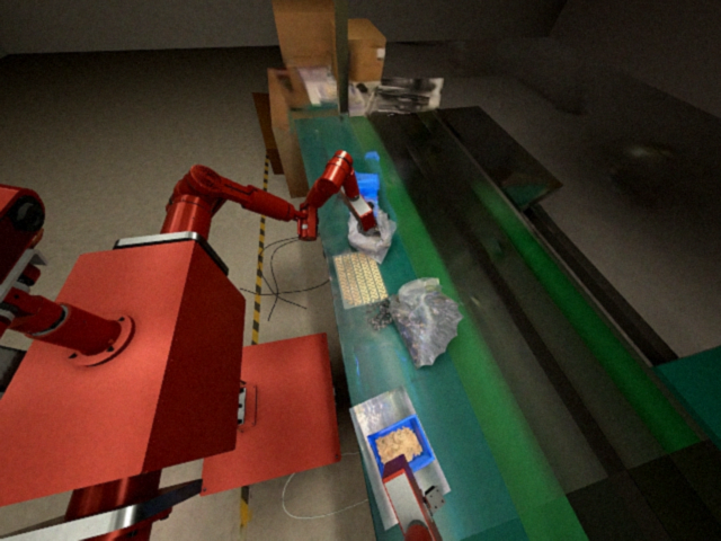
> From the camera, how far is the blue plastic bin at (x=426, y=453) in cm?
61.3
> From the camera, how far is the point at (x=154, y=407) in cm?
26.1
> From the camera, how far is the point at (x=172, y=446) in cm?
27.7
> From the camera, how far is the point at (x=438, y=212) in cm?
118.5
